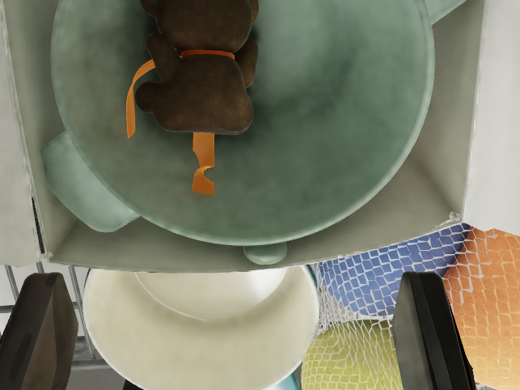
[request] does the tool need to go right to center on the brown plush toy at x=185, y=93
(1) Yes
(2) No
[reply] 2
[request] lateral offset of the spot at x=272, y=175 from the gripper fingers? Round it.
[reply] Right 1 centimetre
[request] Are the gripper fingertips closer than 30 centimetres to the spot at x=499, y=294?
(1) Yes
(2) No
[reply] 1
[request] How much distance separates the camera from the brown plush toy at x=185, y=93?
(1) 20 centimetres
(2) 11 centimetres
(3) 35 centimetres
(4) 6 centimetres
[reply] 1
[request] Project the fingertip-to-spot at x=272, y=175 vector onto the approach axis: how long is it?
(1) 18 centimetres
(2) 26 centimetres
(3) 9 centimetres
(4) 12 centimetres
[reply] 3
